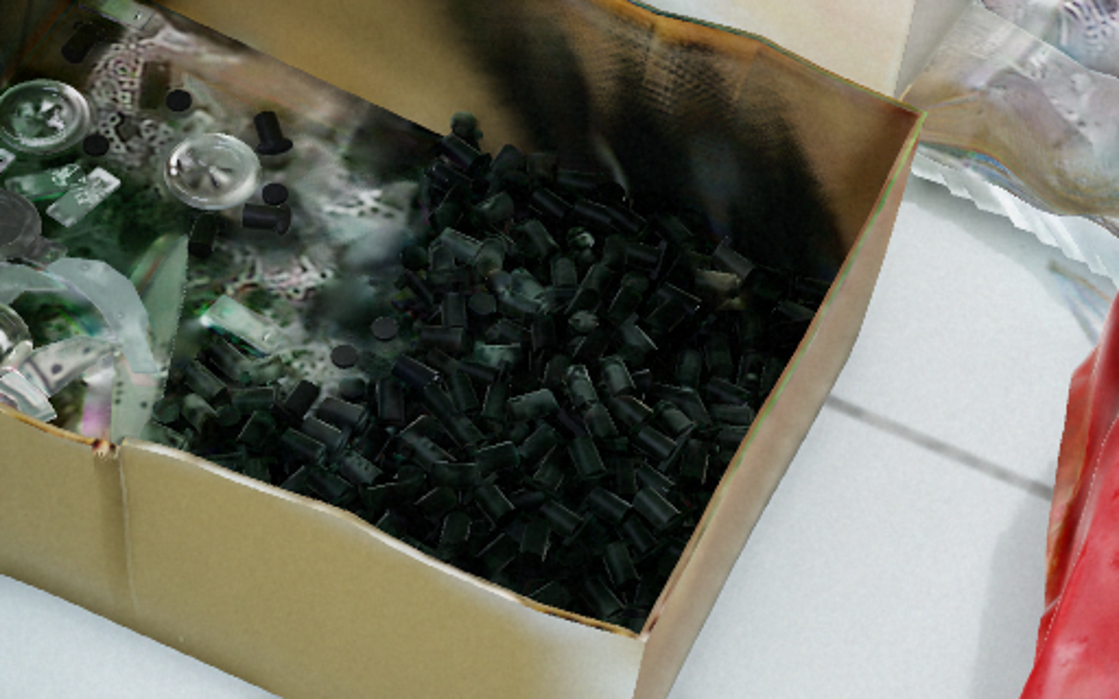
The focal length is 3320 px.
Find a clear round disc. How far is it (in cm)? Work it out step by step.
Location: (224, 162)
Endpoints: (164, 171), (261, 171)
Span in the image = 261 - 164 = 97 px
Physical span ≈ 3.5 cm
Distance from the camera = focal length · physical span / span in the image = 3320 · 3.5 / 97 = 119.8 cm
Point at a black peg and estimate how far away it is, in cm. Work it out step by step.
Location: (578, 304)
Endpoints: (561, 325), (597, 292)
Span in the image = √((597 - 561)² + (325 - 292)²) = 49 px
Physical span ≈ 1.8 cm
Distance from the camera = focal length · physical span / span in the image = 3320 · 1.8 / 49 = 122.0 cm
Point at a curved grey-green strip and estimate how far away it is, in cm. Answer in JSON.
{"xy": [121, 309], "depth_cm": 117.2}
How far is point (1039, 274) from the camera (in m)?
1.230
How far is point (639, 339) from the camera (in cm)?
115.1
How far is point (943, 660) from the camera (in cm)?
112.1
